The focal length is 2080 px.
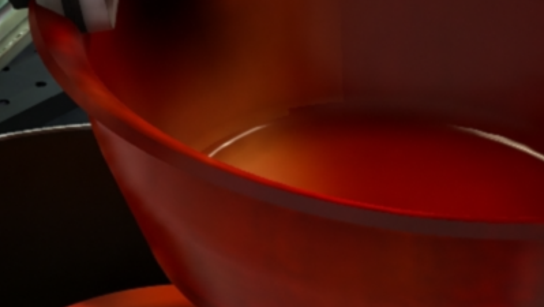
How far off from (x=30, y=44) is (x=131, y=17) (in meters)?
0.627

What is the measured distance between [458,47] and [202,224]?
124 millimetres

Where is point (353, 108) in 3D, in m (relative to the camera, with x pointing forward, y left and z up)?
(0.470, -0.019, 0.010)

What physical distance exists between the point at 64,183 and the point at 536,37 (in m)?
0.305

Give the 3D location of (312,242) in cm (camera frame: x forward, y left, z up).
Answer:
(35.2, -0.7, -1.5)

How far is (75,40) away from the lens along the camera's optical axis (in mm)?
387

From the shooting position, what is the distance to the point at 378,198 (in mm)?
441

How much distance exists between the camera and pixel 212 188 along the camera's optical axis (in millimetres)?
356

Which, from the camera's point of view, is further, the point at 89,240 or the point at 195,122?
the point at 89,240

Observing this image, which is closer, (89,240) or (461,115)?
(461,115)

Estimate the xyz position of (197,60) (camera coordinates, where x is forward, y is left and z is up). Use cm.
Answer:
(44.9, 1.6, 2.0)

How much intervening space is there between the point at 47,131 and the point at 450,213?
312 mm

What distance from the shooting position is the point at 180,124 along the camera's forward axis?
44.4cm

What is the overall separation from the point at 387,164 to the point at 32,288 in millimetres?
323

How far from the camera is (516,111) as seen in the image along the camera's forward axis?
46.6 cm

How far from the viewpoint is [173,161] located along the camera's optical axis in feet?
1.141

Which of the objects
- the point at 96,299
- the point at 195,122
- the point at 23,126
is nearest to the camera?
the point at 195,122

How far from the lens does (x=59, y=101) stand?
1.007 metres

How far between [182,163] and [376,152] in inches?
4.61

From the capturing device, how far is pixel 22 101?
0.996 m

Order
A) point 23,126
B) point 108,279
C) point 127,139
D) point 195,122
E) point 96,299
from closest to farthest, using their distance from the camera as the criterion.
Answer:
1. point 127,139
2. point 195,122
3. point 96,299
4. point 108,279
5. point 23,126

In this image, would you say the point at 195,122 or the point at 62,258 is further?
the point at 62,258

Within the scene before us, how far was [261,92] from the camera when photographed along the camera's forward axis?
1.514 ft
